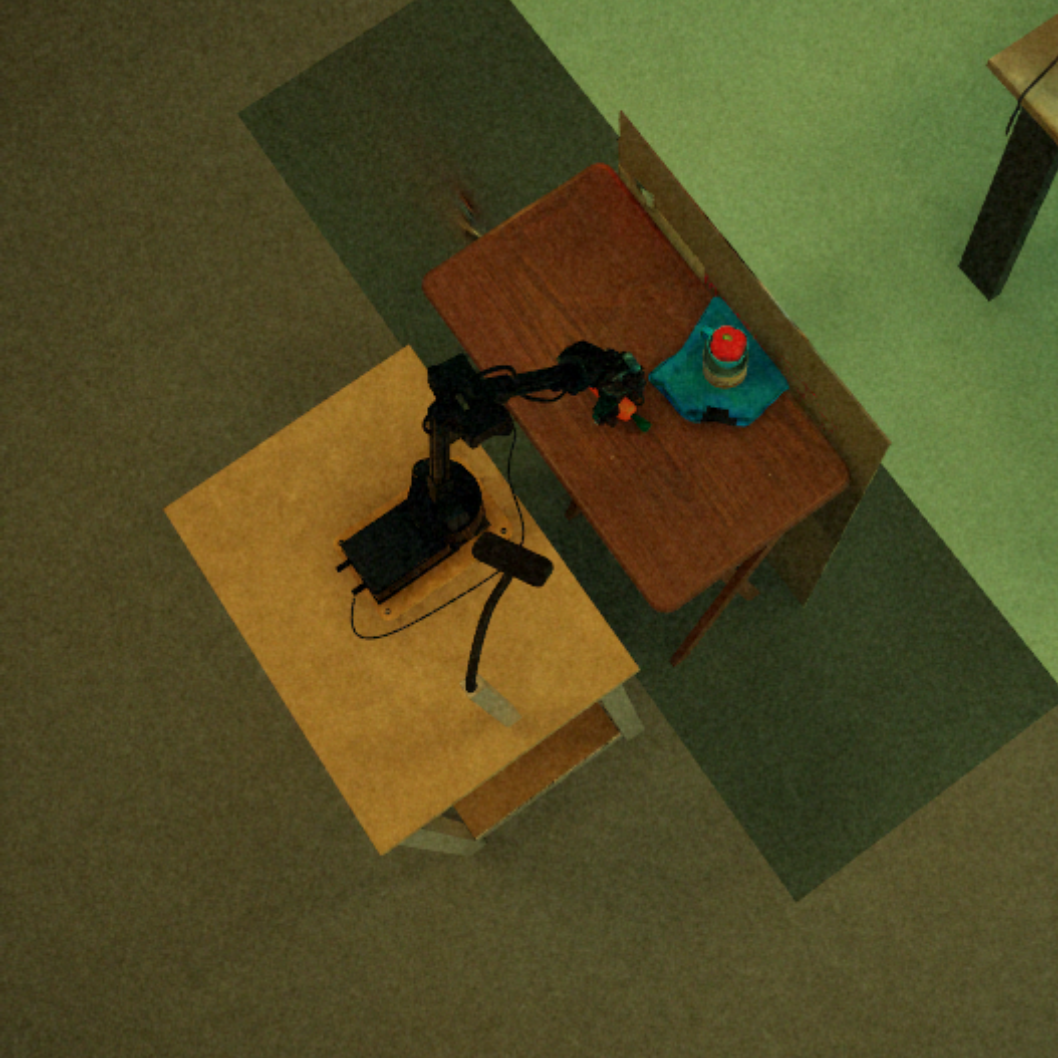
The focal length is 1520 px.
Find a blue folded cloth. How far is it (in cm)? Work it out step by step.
Location: (697, 398)
Edges: (686, 340), (758, 417)
Size in the image = √((758 - 686)² + (417 - 340)²) = 105 px
Actual size ≈ 15.2 cm
Depth = focal length × actual size / size in the image = 1520 × 15.2 / 105 = 220.0 cm
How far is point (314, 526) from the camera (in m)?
2.125
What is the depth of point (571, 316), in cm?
218.9
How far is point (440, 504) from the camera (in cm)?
197.7
